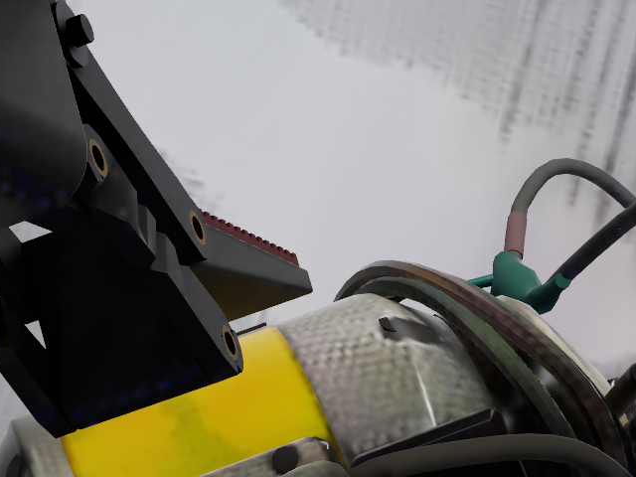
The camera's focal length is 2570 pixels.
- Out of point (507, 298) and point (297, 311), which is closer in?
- point (507, 298)
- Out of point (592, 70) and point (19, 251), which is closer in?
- point (19, 251)
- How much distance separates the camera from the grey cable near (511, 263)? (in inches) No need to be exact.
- 33 inches
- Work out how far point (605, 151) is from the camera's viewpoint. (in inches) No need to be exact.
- 36 inches
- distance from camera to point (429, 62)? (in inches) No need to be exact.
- 37 inches
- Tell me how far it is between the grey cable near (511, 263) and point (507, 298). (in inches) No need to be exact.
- 8 inches
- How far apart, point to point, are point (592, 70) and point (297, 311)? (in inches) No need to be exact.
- 6 inches
